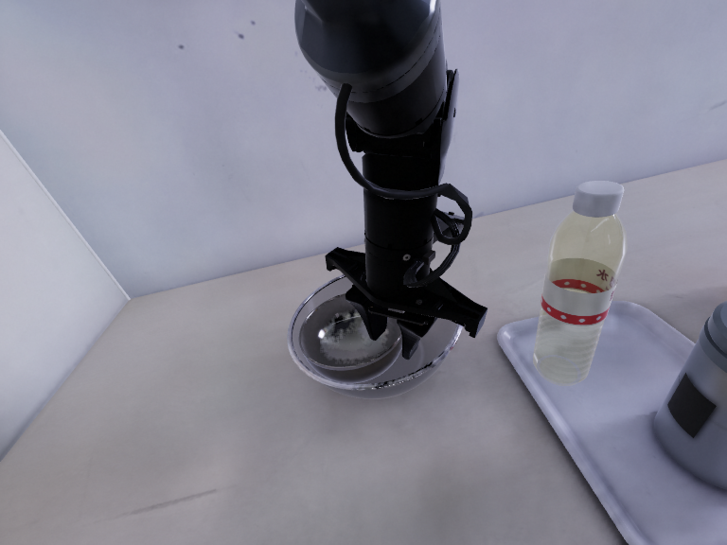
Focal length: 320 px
The depth of the water bottle near (593, 230) is 25.0 cm.
Looking through the camera, the surface at (210, 58) is about 50.6 cm away.
Of the surface at (350, 526) and the surface at (630, 360), the more distant from the viewpoint is the surface at (630, 360).
In the real scene, the surface at (350, 526) and the water bottle near (593, 230) are separated by 32.7 cm, point to point.
From the surface at (210, 58) to the surface at (62, 105) it is 25.4 cm.
